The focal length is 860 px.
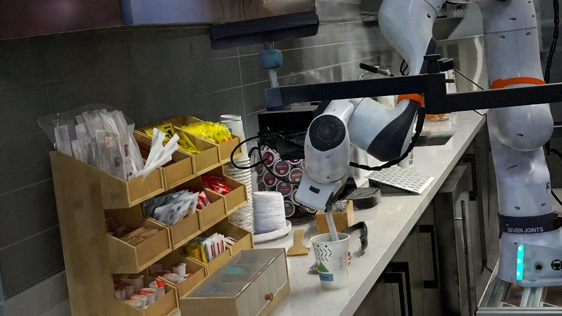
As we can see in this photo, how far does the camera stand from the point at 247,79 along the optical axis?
3.074m

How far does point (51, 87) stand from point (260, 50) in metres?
1.429

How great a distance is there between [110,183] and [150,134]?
1.226 feet

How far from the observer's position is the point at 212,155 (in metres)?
2.089

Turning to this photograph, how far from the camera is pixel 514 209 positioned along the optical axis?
1.803 meters

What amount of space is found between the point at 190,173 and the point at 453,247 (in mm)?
1507

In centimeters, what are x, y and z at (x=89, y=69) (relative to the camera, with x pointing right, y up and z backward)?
(-45.7, 21.0, -204.4)

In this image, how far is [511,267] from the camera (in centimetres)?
181.6

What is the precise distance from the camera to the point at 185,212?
74.33 inches

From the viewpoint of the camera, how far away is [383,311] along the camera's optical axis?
2.245 metres

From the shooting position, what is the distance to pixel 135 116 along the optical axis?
2252 mm

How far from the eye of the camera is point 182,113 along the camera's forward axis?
8.310 ft

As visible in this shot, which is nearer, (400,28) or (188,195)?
(400,28)

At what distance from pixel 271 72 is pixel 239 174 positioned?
1057mm

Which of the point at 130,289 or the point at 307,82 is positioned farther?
the point at 307,82

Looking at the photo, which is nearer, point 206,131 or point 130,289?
point 130,289

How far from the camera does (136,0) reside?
1.541 m

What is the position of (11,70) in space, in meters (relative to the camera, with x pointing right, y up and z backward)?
(-0.551, 0.179, -1.754)

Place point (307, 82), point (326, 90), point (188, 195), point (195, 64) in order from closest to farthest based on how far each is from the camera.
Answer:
point (326, 90), point (188, 195), point (195, 64), point (307, 82)

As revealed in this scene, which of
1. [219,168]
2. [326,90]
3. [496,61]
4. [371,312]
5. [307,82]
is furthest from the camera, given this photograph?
[307,82]

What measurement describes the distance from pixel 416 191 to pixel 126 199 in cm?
143.2

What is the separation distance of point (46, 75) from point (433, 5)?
841 mm

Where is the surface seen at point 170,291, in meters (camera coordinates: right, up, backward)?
(-0.235, -0.283, -1.825)
